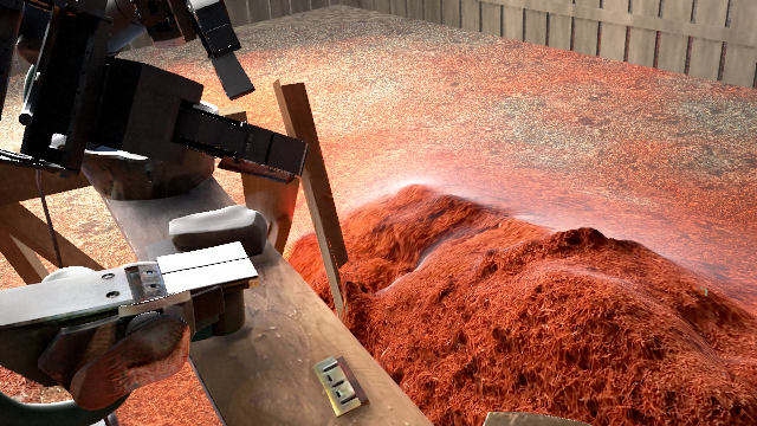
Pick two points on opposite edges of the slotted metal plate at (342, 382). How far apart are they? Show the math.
True span ≈ 3.1 cm
Edge pixels: (326, 391), (355, 377)
Span in the image = √((355 - 326)² + (391 - 377)²) = 32 px
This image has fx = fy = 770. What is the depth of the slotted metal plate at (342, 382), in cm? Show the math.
Depth = focal length × true span / span in the image = 770 × 3.1 / 32 = 74.6 cm
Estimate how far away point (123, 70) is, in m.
0.466
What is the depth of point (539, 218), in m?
1.970
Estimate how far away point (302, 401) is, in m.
0.730
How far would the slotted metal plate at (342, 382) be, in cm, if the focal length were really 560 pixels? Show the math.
Depth = focal length × true span / span in the image = 560 × 3.1 / 32 = 54.2 cm
